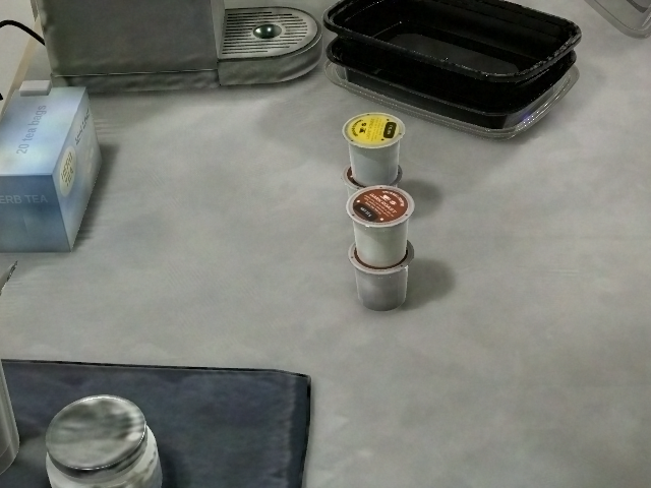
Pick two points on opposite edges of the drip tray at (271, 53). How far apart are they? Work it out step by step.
Actual size ≈ 10.3 cm
Opposite edges: (219, 47), (323, 42)
Apparent size = sqrt((323 - 219)^2 + (47 - 42)^2) = 104 px
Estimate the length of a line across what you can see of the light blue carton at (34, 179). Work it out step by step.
Actual size ≈ 15.8 cm
Opposite edges: (9, 252), (67, 86)
Apparent size = sqrt((67 - 9)^2 + (252 - 86)^2) = 176 px
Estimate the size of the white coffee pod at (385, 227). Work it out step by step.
Actual size ≈ 6.0 cm
Opposite edges: (375, 186), (394, 264)
Apparent size = sqrt((394 - 375)^2 + (264 - 186)^2) = 80 px
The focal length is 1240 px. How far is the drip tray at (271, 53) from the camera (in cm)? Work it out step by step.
Depth = focal length * actual size / apparent size = 1240 * 10.3 / 104 = 122.8 cm
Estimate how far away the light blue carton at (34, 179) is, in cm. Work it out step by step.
Depth = focal length * actual size / apparent size = 1240 * 15.8 / 176 = 111.3 cm
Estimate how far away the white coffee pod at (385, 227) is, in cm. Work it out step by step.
Depth = focal length * actual size / apparent size = 1240 * 6.0 / 80 = 93.0 cm
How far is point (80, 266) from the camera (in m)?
1.033
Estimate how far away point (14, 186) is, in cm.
100.7
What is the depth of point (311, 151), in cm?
113.4
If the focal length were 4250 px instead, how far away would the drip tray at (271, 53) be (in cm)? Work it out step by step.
Depth = focal length * actual size / apparent size = 4250 * 10.3 / 104 = 420.9 cm
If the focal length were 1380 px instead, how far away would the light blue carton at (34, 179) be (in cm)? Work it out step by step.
Depth = focal length * actual size / apparent size = 1380 * 15.8 / 176 = 123.9 cm
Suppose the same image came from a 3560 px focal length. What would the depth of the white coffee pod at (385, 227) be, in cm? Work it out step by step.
Depth = focal length * actual size / apparent size = 3560 * 6.0 / 80 = 267.0 cm
